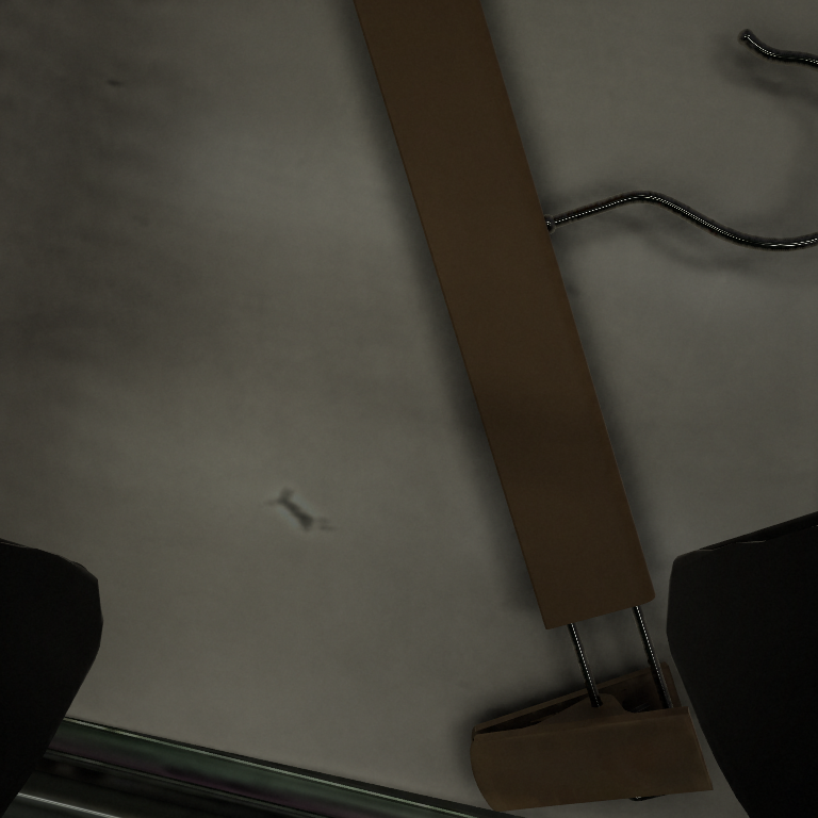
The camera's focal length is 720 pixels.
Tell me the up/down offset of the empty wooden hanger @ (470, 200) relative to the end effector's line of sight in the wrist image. Offset is 0.028 m up.
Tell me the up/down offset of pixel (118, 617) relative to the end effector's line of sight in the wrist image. Offset is 0.082 m down.
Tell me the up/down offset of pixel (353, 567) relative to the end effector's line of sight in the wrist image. Offset is 0.066 m down.
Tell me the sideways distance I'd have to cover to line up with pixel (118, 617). 0.077 m left.
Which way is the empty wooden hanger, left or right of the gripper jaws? The answer is right.
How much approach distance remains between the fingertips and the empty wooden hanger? Around 0.100 m to go.
